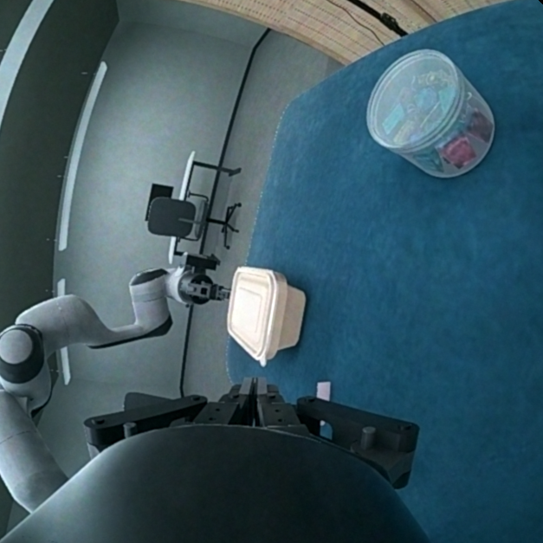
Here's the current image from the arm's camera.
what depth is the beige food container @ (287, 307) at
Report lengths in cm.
37.9 cm.
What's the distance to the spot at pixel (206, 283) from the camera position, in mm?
607 mm.
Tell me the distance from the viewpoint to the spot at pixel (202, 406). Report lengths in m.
0.110 m.
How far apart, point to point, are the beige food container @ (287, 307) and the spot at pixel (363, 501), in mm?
357 mm.
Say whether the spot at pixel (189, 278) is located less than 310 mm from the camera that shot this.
No.
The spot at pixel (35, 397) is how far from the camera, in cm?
33.7 cm.
